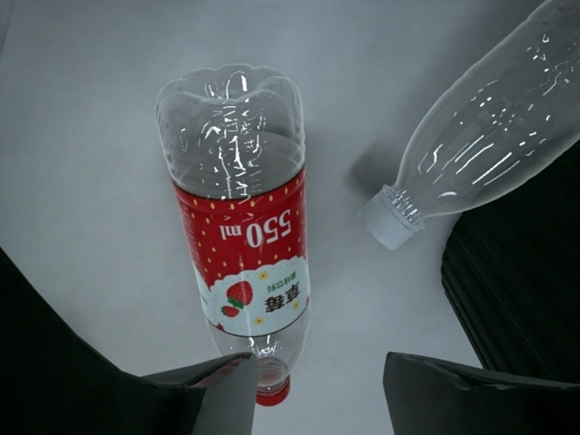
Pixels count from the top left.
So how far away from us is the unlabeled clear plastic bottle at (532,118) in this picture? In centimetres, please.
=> The unlabeled clear plastic bottle at (532,118) sits about 18.2 cm away.
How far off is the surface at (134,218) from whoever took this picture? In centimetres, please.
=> Approximately 24.6 cm.
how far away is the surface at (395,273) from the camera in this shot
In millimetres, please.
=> Somewhere near 311 mm.
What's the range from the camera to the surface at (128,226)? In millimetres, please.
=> It's about 249 mm away.
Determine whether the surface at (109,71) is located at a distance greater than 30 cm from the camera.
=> No.
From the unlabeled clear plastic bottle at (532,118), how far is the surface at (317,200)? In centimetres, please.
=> Around 12.2 cm.
